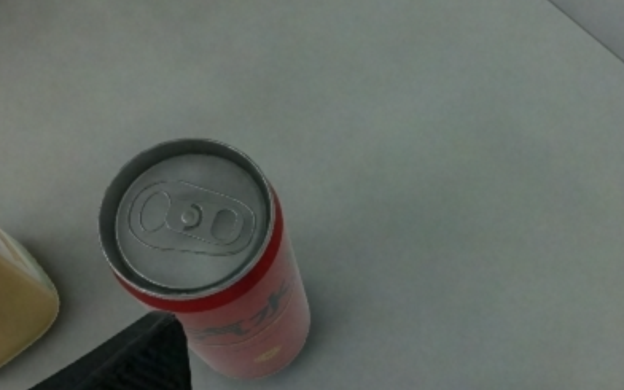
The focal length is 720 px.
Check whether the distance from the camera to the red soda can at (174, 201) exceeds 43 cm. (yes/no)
No.
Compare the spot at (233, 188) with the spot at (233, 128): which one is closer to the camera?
spot at (233, 188)
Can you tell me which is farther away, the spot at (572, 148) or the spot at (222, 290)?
spot at (572, 148)
